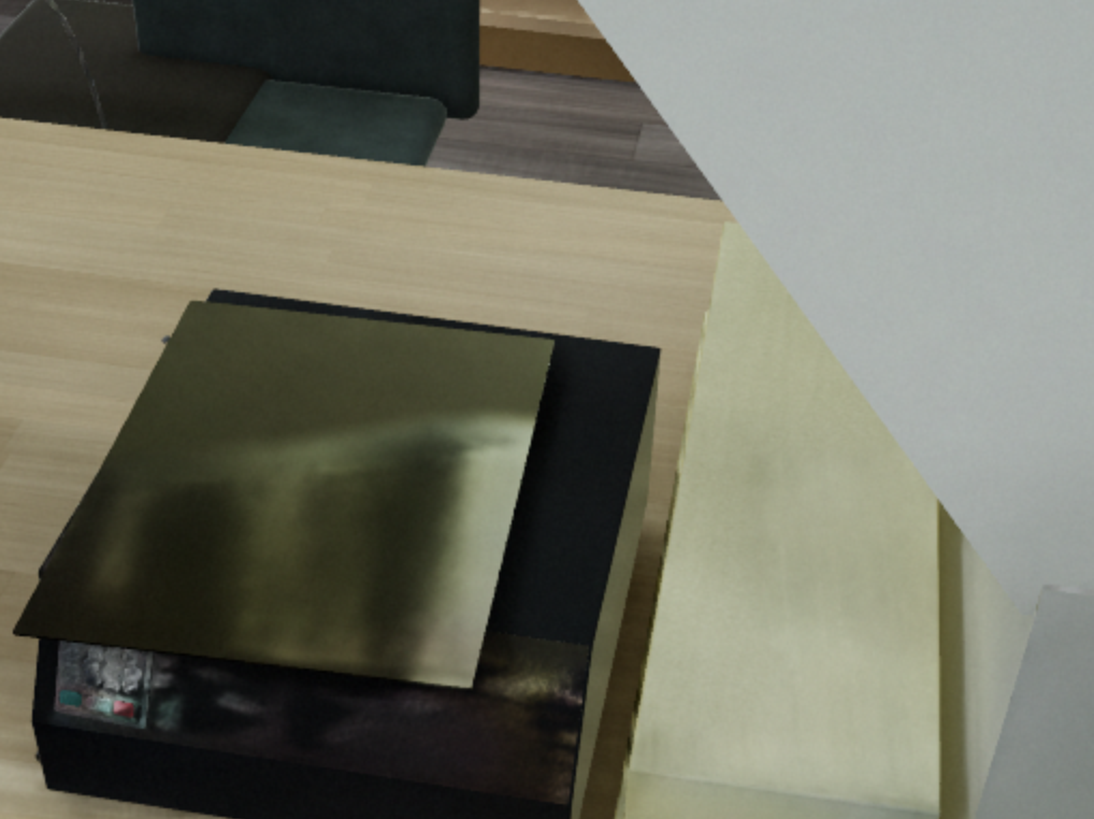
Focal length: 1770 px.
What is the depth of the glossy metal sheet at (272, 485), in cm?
105.3
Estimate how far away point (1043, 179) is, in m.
0.675
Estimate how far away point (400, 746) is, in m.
0.993
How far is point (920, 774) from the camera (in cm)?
91.5
